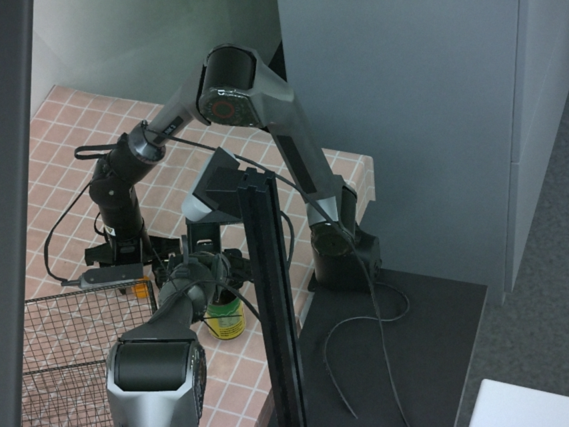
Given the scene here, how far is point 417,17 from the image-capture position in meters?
2.275

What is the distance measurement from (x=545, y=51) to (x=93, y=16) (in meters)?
0.907

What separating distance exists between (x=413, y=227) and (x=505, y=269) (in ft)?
0.713

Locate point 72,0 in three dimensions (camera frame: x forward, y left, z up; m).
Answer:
(2.295, 0.388, 0.389)

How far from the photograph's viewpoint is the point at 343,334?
1790 mm

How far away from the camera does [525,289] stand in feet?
9.238

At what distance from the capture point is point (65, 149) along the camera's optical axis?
7.094ft

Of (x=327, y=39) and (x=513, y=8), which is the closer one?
(x=513, y=8)

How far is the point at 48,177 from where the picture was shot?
6.948 ft

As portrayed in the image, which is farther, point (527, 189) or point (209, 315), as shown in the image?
point (527, 189)

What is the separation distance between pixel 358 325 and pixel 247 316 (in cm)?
17.6

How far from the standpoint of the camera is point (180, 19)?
2.790 m

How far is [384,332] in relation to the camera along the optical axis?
70.31 inches

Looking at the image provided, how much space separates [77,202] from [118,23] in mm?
555

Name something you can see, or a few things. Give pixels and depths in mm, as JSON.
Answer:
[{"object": "black wire container", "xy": [154, 305], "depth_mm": 1653}]

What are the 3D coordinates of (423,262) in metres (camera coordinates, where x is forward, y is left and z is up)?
(2.764, -0.305, -0.107)

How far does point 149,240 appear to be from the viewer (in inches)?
72.75

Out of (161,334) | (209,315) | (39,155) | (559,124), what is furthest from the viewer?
(559,124)
